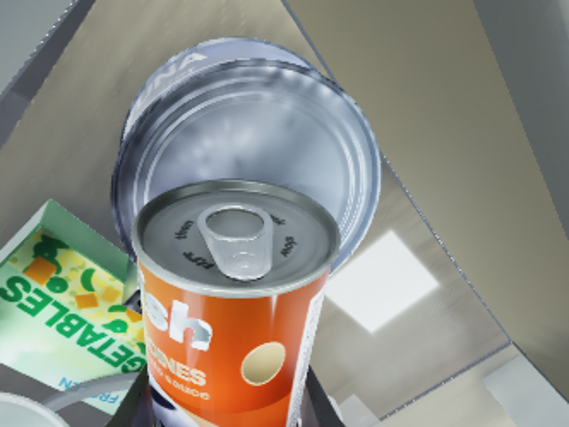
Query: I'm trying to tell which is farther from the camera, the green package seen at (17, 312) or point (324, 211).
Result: the green package seen at (17, 312)
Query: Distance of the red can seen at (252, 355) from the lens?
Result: 10.1 centimetres
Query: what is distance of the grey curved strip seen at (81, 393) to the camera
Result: 16.7 centimetres
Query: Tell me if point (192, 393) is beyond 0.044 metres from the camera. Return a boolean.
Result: true
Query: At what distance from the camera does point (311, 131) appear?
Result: 13.3 centimetres
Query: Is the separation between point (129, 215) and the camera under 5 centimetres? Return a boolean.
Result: false
